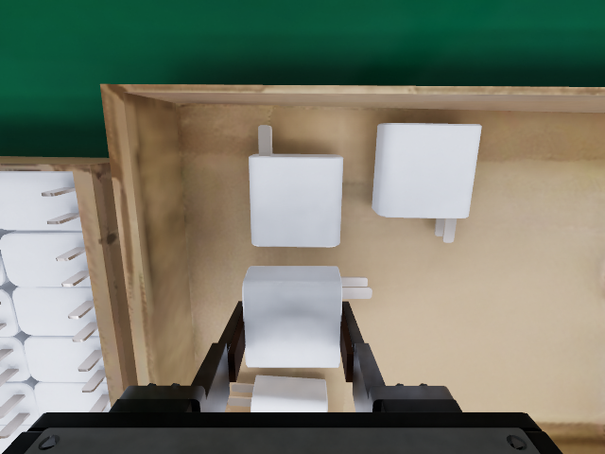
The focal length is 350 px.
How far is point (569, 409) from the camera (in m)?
0.26
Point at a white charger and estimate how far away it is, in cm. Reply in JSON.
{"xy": [305, 330], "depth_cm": 17.5}
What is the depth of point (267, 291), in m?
0.17
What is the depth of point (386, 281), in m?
0.23
